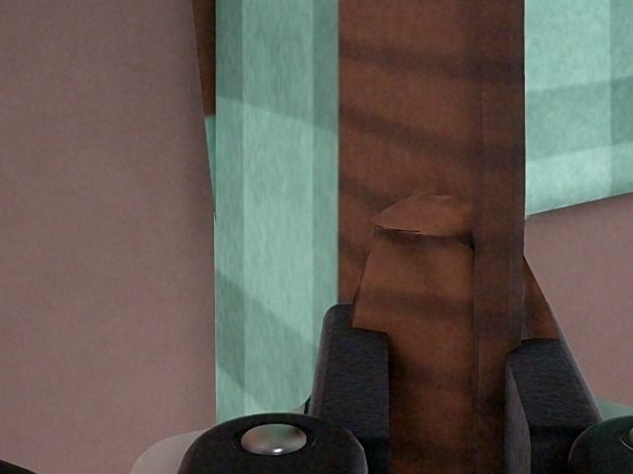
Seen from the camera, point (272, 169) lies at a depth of fifteen centimetres.
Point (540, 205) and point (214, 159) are nine centimetres apart.
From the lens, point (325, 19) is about thirteen centimetres away.
